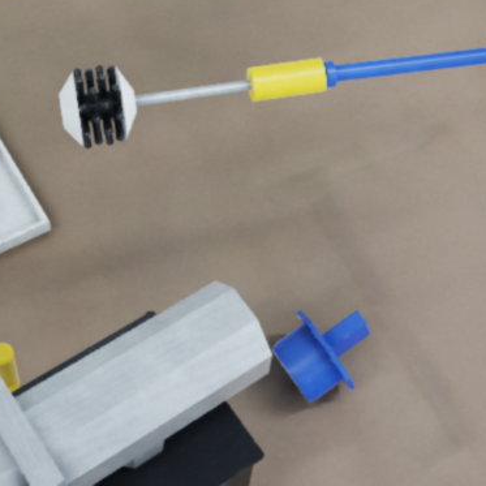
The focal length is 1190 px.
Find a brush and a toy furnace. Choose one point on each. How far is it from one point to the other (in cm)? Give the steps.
Brush: at (84, 106), depth ≈ 66.2 cm
Toy furnace: at (184, 434), depth ≈ 71.2 cm
Difference across the image ≈ 20.3 cm
Depth difference = 71.2 − 66.2 = 5.0 cm
Distance = √(difference across the image² + depth difference²) = √(20.3² + 5.0²) = 20.9 cm
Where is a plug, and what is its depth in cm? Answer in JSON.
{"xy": [305, 344], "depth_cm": 82.9}
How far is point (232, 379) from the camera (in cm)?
67.3
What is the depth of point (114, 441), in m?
0.641
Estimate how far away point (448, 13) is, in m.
1.102
